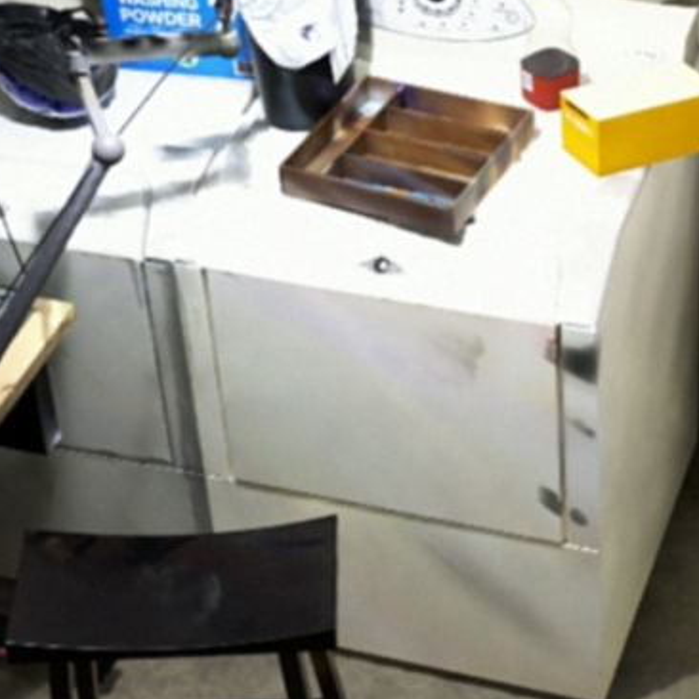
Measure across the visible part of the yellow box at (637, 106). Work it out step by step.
Actual size ≈ 14.5 cm
Edge pixels: (630, 74), (652, 164)
Size in pixels = √((652 - 630)² + (164 - 74)²) = 93 px
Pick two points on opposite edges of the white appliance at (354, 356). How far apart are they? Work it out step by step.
Actual size ≈ 56.9 cm
Edge pixels: (214, 335), (561, 388)
Size in pixels = √((561 - 214)² + (388 - 335)²) = 351 px
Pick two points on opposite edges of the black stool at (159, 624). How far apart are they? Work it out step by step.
Actual size ≈ 45.4 cm
Edge pixels: (6, 632), (337, 616)
Size in pixels = √((337 - 6)² + (632 - 616)²) = 331 px
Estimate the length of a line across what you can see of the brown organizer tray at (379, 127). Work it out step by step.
Actual size ≈ 32.1 cm
Edge pixels: (313, 128), (504, 175)
Size in pixels = √((504 - 313)² + (175 - 128)²) = 197 px
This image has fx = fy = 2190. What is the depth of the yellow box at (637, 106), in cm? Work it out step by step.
Depth = focal length · actual size / size in pixels = 2190 · 14.5 / 93 = 341.5 cm
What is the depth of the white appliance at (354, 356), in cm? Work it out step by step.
Depth = focal length · actual size / size in pixels = 2190 · 56.9 / 351 = 355.0 cm
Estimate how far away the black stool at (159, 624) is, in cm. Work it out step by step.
Depth = focal length · actual size / size in pixels = 2190 · 45.4 / 331 = 300.4 cm
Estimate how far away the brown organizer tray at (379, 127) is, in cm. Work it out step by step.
Depth = focal length · actual size / size in pixels = 2190 · 32.1 / 197 = 356.8 cm
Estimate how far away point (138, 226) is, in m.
3.479
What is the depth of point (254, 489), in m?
3.656
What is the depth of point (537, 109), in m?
3.568
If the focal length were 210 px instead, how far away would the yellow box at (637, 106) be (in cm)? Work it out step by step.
Depth = focal length · actual size / size in pixels = 210 · 14.5 / 93 = 32.7 cm
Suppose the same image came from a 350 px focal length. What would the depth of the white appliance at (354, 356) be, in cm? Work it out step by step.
Depth = focal length · actual size / size in pixels = 350 · 56.9 / 351 = 56.7 cm
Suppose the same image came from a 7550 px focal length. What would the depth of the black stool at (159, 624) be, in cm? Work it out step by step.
Depth = focal length · actual size / size in pixels = 7550 · 45.4 / 331 = 1035.6 cm
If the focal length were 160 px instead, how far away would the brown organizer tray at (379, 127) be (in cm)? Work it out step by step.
Depth = focal length · actual size / size in pixels = 160 · 32.1 / 197 = 26.1 cm
